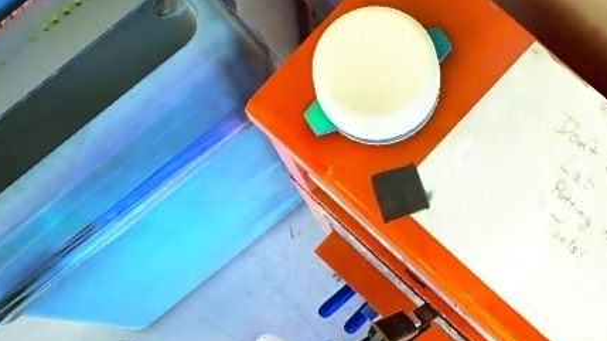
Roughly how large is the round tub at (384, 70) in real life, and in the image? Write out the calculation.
Physical size ≈ 13.1 cm
Edges: (366, 144), (390, 8)
Size in the image = √((390 - 366)² + (144 - 8)²) = 138 px
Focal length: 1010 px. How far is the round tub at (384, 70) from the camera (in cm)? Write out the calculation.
Distance = focal length × physical size / size in the image = 1010 × 13.1 / 138 = 95.9 cm
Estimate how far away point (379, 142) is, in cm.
100.6
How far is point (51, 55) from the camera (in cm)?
120.8
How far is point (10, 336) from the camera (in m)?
2.01
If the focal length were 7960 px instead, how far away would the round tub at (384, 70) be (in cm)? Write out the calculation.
Distance = focal length × physical size / size in the image = 7960 × 13.1 / 138 = 755.6 cm
